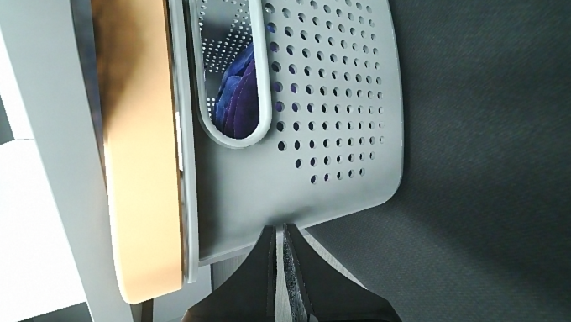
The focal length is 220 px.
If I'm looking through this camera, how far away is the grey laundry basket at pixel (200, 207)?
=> Approximately 94 millimetres.
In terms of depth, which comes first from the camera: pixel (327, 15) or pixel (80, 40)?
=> Pixel (80, 40) is closer to the camera.
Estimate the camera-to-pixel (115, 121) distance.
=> 71 millimetres or so.
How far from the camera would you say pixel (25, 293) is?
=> About 203 millimetres.
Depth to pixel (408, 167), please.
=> That's 184 millimetres.
